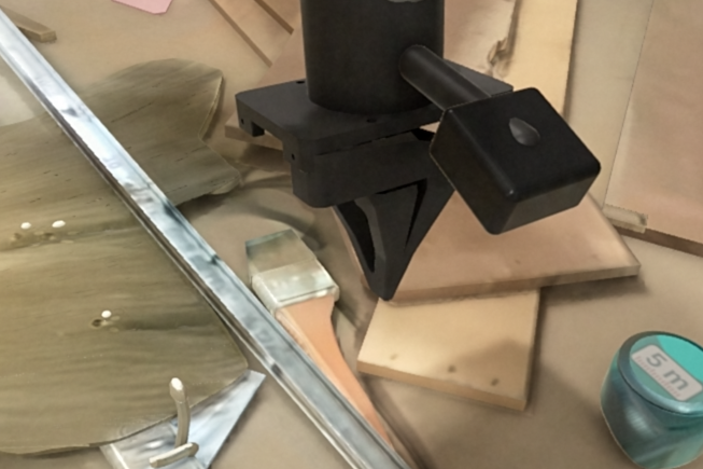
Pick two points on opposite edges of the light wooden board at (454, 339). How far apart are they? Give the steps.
Real size ≈ 9.1 cm
Edge pixels: (368, 328), (532, 349)
Apparent size = √((532 - 368)² + (349 - 328)²) = 165 px
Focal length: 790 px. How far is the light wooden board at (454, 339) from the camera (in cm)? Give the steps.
Depth = focal length · real size / apparent size = 790 · 9.1 / 165 = 43.6 cm
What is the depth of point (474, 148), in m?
0.251
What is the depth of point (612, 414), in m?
0.397
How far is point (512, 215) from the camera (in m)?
0.250
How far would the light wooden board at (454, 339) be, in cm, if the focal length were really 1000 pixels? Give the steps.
Depth = focal length · real size / apparent size = 1000 · 9.1 / 165 = 55.2 cm
